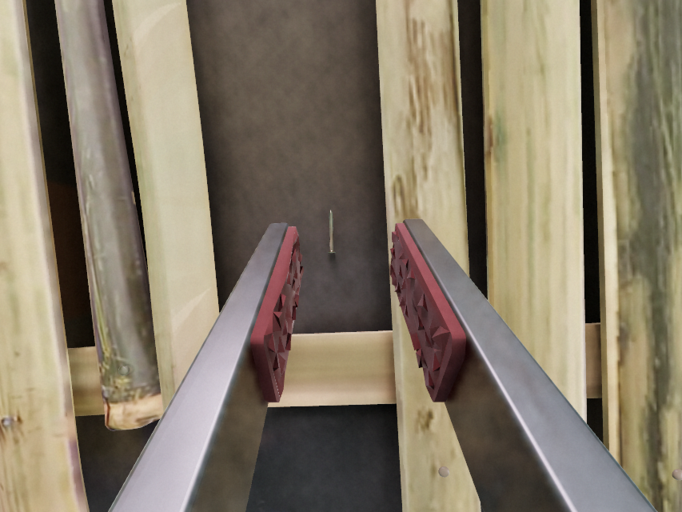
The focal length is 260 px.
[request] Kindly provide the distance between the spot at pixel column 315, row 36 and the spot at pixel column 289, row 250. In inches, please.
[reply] about 4.7 inches
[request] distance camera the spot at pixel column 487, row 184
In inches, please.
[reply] about 4.1 inches
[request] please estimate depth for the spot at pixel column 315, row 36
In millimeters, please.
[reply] about 122 millimeters
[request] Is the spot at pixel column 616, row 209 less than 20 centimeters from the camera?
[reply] yes
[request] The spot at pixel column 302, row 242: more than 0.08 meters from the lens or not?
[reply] yes
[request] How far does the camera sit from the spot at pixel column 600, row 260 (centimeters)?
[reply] about 10.9 centimeters
